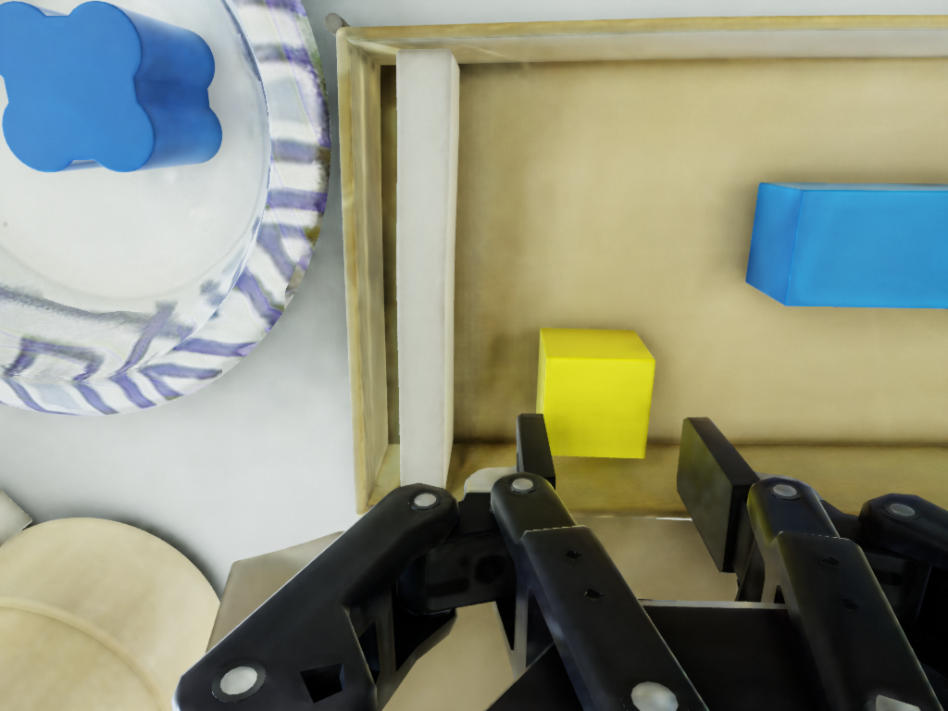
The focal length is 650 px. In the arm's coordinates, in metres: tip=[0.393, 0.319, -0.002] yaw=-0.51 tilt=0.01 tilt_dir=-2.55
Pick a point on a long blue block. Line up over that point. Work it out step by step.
Long blue block: pixel (898, 228)
Spot straight below the gripper: (604, 430)
Offset right in the picture ≈ 0.067 m
Offset up in the picture ≈ 0.056 m
Picture right, in the arm's axes = (cos(yaw), sin(yaw)) = (cos(-0.51), sin(-0.51)) = (0.873, -0.488)
Picture up, in the arm's axes = (-sin(yaw), cos(yaw)) = (0.488, 0.873)
Move = offset right × picture right + offset up × picture up = 0.067 × (0.873, -0.488) + 0.056 × (0.488, 0.873) = (0.086, 0.016) m
New position = tip + move = (0.393, 0.319) + (0.086, 0.016) = (0.479, 0.335) m
Length of the move = √(0.086² + 0.016²) = 0.087 m
Lined up to begin with (within 0.02 m)? 0.087 ≥ 0.02, so no
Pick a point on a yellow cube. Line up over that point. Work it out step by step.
Yellow cube: pixel (607, 402)
Spot straight below the gripper: (604, 430)
Offset right in the picture ≈ 0.001 m
Offset up in the picture ≈ 0.009 m
Picture right, in the arm's axes = (cos(yaw), sin(yaw)) = (cos(-0.51), sin(-0.51)) = (0.873, -0.488)
Picture up, in the arm's axes = (-sin(yaw), cos(yaw)) = (0.488, 0.873)
Move = offset right × picture right + offset up × picture up = 0.001 × (0.873, -0.488) + 0.009 × (0.488, 0.873) = (0.005, 0.007) m
New position = tip + move = (0.393, 0.319) + (0.005, 0.007) = (0.398, 0.326) m
Length of the move = √(0.005² + 0.007²) = 0.009 m
Lined up to begin with (within 0.02 m)? 0.009 < 0.02, so yes
